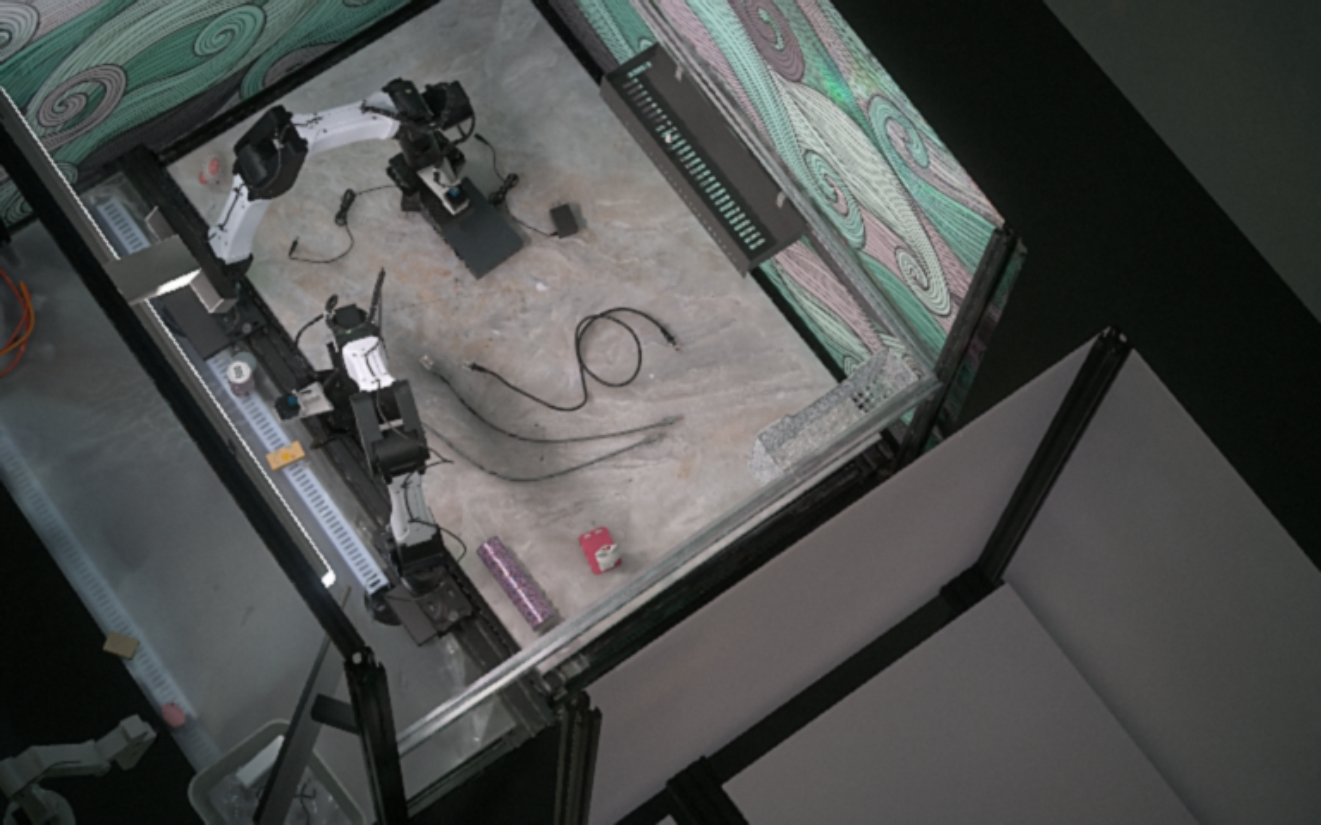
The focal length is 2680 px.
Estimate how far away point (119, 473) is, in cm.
439.2
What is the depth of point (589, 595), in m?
4.364
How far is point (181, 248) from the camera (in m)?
3.546
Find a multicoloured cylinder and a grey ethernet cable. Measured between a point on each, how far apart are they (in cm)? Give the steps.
Multicoloured cylinder: at (497, 559), depth ≈ 433.1 cm
Grey ethernet cable: at (680, 416), depth ≈ 447.2 cm
Difference across the image ≈ 37.4 cm
Depth difference = 447.2 − 433.1 = 14.1 cm
Distance = √(difference across the image² + depth difference²) = √(37.4² + 14.1²) = 40.0 cm
